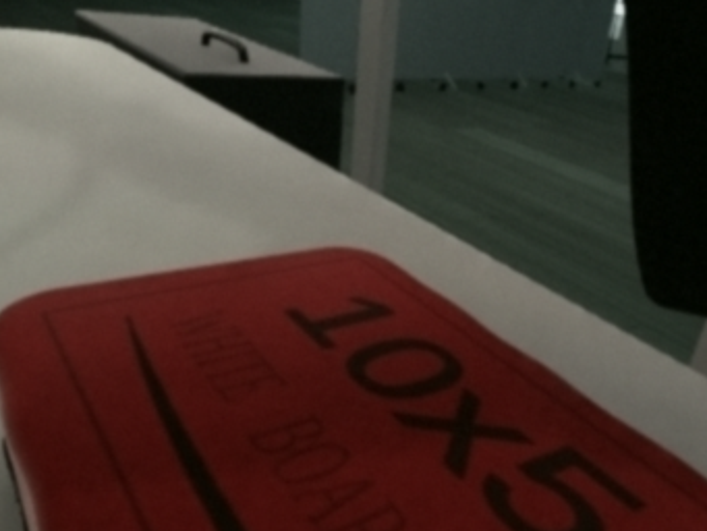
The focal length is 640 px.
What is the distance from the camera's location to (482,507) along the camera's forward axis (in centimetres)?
5.3

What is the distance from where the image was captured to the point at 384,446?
61mm

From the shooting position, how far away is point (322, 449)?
6.0 centimetres

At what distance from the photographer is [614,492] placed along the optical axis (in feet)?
0.182

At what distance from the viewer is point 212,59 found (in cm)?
86.3

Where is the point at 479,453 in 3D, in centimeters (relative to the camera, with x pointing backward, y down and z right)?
(-6.0, 1.9, 1.3)

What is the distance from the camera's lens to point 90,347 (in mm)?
74

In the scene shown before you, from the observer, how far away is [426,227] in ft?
0.586

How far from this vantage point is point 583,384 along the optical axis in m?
0.110

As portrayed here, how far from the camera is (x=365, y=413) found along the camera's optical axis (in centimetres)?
6.5

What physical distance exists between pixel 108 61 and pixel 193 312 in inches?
12.62

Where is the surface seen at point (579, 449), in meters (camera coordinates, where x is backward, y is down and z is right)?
(-0.061, 0.019, 0.023)

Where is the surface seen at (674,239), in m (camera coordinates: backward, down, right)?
(-0.079, -0.003, 0.042)
